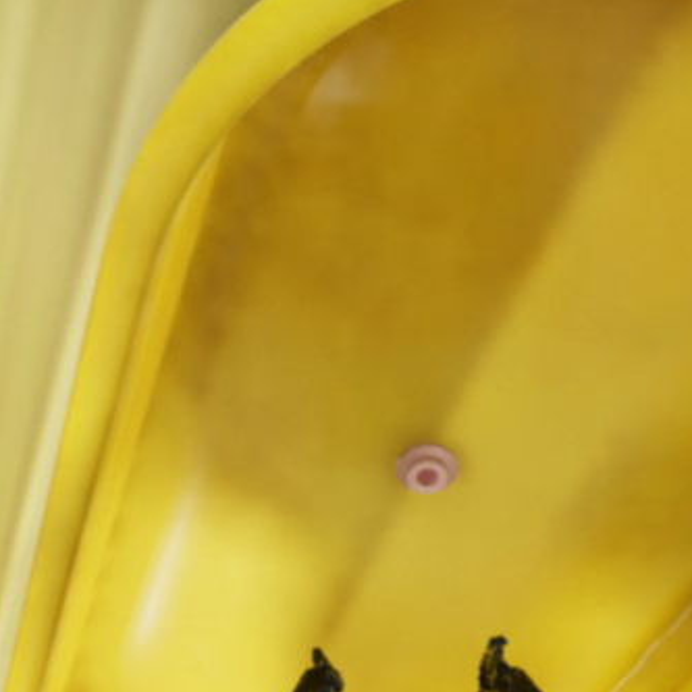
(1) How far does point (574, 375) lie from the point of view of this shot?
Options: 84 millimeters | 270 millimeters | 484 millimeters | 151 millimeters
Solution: 151 millimeters
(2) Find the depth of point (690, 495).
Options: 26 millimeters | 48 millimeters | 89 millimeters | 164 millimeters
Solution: 164 millimeters
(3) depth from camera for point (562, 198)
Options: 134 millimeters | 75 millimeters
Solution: 134 millimeters
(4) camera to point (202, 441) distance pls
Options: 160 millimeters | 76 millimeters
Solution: 160 millimeters
